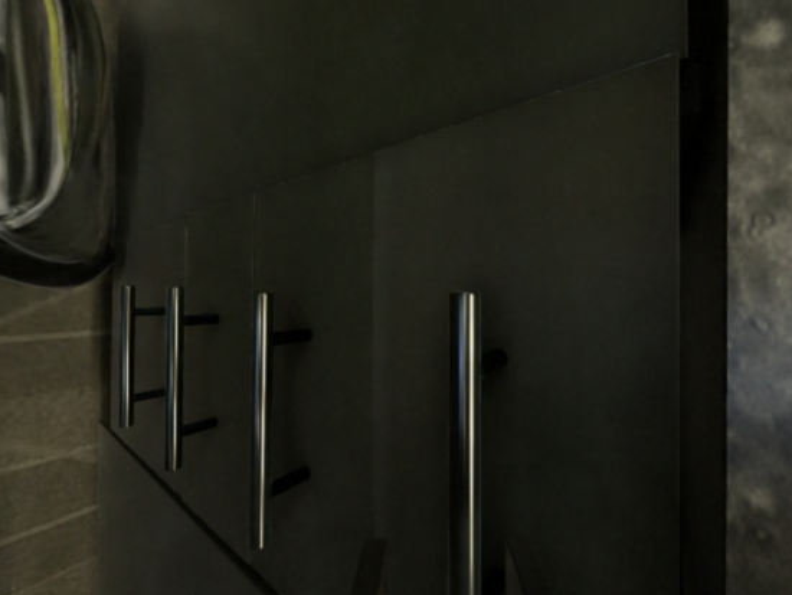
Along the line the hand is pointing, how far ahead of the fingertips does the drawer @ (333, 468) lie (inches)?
About 4.4 inches.
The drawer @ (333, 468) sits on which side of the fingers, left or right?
Left.
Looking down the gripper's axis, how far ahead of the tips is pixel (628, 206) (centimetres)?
About 1.7 centimetres.
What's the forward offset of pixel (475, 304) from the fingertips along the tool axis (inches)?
About 0.6 inches.
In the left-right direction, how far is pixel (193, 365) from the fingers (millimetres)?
Left: 243 millimetres.
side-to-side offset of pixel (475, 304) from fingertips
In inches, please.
Right: 0.4 inches.
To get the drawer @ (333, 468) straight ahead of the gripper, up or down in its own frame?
Down.
